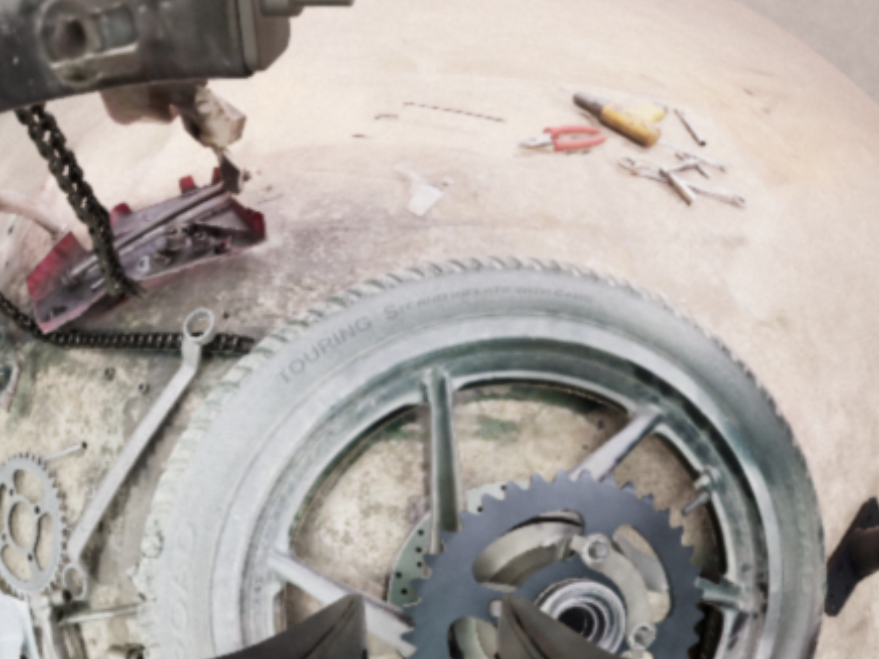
The black sprocket at pixel (448, 591) or the silver ring spanner at pixel (162, 404): which one is nearer the fingertips?
black sprocket
Along the gripper's axis, how far is the drive chain at pixel (99, 220) ahead of the jaws (millimetres)? Number only.
166
Distance the end effector must still advance to draw even with the spot at pixel (708, 448) (millimetres)? Number only.
243
How far sideways, vertically and forward or back is the spot at pixel (587, 635) from the tool tip (millimetres)?
right 88 / down 115 / forward 111
